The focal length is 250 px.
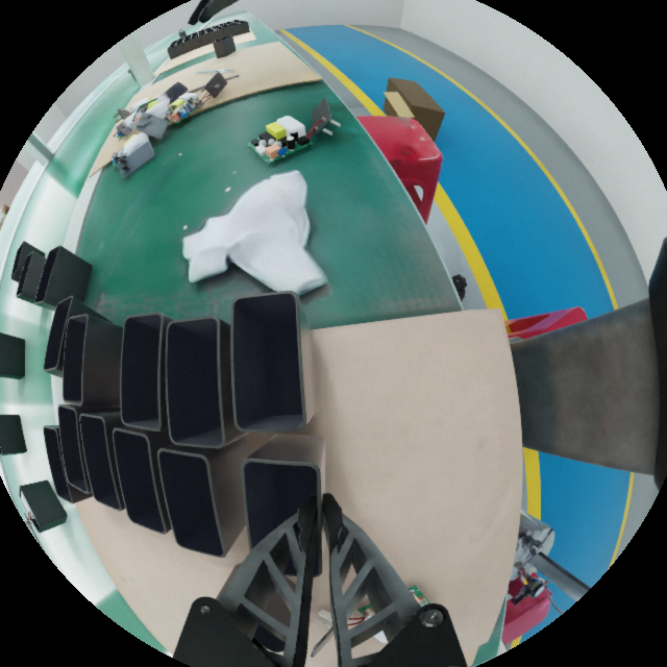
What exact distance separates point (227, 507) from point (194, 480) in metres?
0.032

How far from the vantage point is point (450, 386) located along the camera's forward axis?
0.139 metres

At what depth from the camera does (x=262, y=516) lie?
87 millimetres

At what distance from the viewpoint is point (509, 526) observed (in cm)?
11.6

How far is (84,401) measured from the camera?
88 mm

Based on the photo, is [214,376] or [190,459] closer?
[190,459]

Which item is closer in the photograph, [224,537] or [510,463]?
[224,537]

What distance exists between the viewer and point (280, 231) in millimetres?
150

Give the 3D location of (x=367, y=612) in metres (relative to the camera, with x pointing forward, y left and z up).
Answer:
(0.097, -0.024, -0.201)

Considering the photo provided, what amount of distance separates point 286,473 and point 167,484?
0.063m

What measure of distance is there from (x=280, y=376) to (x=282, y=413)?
0.068 ft

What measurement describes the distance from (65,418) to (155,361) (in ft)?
0.291

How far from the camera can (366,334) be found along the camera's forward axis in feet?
0.477

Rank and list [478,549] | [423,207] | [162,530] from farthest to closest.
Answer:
[423,207] > [478,549] > [162,530]

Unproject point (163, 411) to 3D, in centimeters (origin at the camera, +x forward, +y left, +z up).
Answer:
(8.9, 7.5, -3.4)

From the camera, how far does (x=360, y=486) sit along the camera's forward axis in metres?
0.127

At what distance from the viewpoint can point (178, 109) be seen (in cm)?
19.2
